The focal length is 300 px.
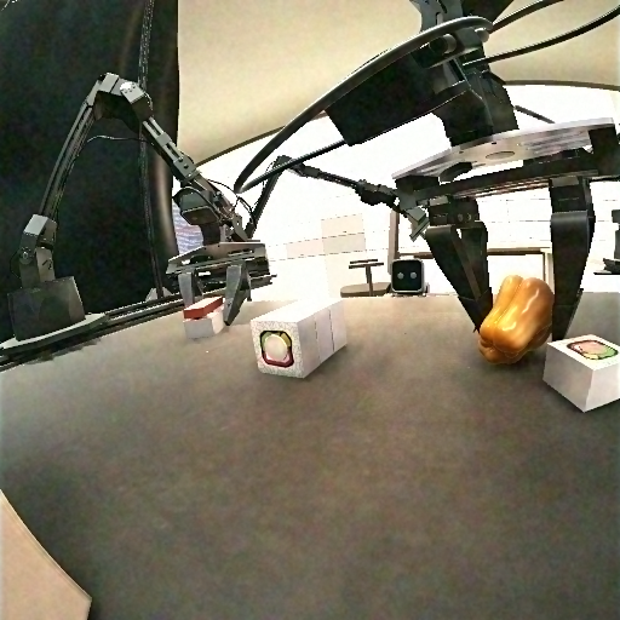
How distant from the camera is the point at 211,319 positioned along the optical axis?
1.027 ft

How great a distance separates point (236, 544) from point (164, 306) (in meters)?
0.521

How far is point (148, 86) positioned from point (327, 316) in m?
0.892

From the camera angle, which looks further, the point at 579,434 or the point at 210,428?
the point at 210,428

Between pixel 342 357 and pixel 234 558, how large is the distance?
0.523 ft

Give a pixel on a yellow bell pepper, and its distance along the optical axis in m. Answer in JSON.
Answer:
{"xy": [530, 302], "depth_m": 0.139}

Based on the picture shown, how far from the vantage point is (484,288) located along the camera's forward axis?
0.591 ft

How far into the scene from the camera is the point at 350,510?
78 millimetres

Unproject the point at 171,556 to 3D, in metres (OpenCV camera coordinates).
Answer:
(-0.040, 0.072, 0.061)

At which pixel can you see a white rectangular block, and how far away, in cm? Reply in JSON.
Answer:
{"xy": [208, 327], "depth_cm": 31.4}

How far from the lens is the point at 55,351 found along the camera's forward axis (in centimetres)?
33.1

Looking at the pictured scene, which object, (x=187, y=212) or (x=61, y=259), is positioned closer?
(x=187, y=212)

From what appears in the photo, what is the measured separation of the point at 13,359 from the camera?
273 mm

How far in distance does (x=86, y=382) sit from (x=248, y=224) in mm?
632

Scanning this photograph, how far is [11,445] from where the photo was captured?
0.341 feet

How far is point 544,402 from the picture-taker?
107 mm

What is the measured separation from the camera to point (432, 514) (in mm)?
70

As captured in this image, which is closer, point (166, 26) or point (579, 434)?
point (579, 434)

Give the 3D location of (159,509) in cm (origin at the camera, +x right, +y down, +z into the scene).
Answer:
(-5.3, 7.0, 8.0)

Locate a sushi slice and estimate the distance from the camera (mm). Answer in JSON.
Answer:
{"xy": [334, 325], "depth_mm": 220}
